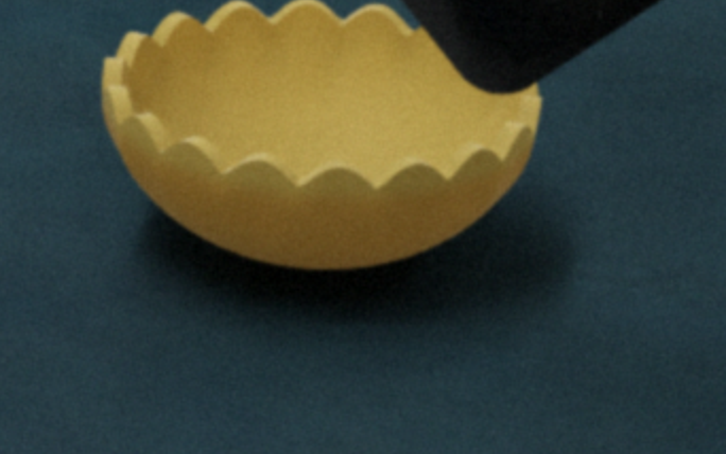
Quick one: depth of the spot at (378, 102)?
56.1 centimetres

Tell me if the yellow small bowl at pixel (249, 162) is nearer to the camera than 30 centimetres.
no

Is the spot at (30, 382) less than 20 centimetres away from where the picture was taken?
no

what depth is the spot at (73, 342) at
52.2 centimetres

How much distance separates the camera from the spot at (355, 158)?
55.8 centimetres

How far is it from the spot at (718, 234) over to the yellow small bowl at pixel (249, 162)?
6.4 centimetres

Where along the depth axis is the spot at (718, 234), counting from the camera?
55.7 centimetres

